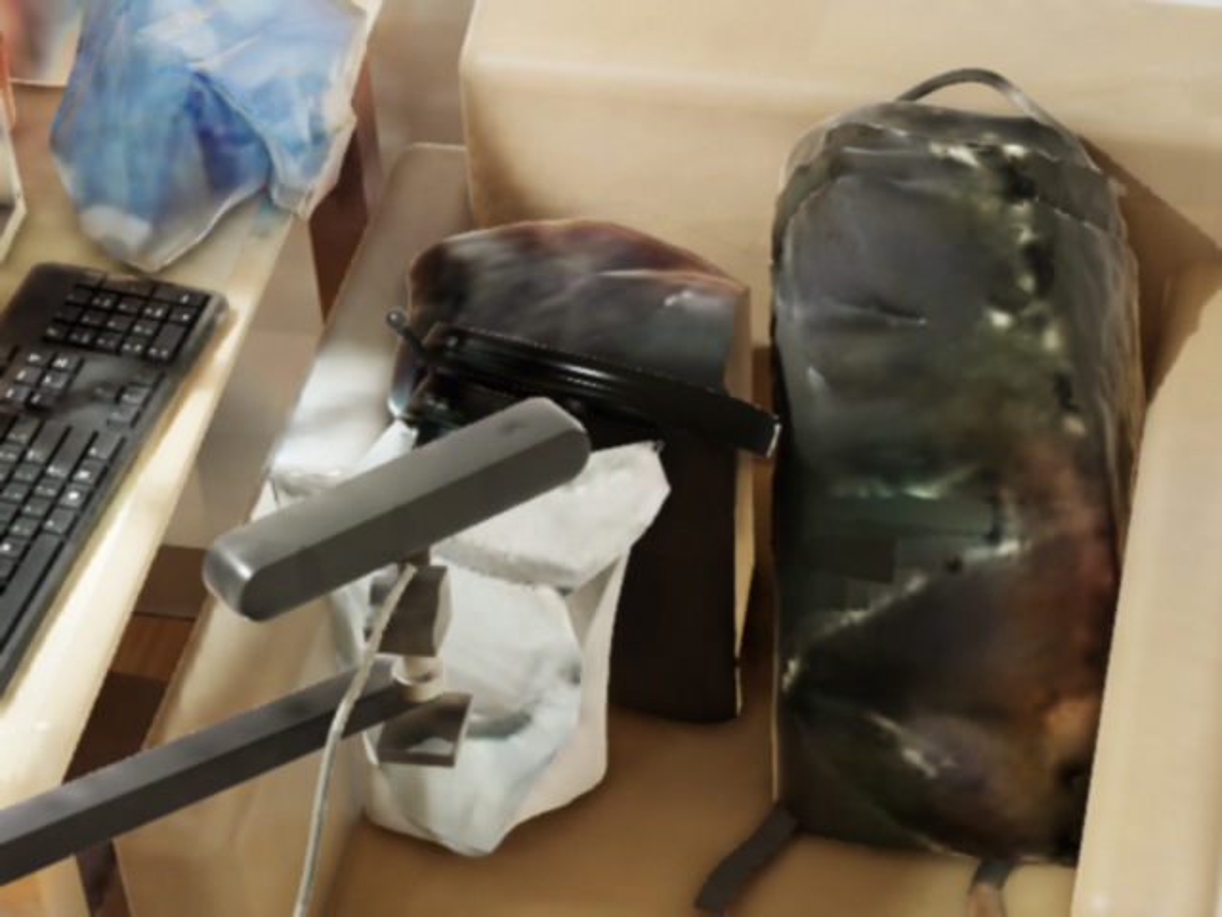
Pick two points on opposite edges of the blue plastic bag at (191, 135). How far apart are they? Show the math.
Physical span ≈ 21.7 cm
Endpoints: (52, 135), (350, 135)
Apparent span = 350 - 52 = 298 px
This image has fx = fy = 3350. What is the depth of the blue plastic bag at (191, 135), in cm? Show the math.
Depth = focal length · physical span / apparent span = 3350 · 21.7 / 298 = 243.9 cm
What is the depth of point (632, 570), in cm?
232.0
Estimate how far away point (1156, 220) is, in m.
2.364
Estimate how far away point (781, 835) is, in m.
2.305
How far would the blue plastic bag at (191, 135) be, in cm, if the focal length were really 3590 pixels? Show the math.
Depth = focal length · physical span / apparent span = 3590 · 21.7 / 298 = 261.4 cm
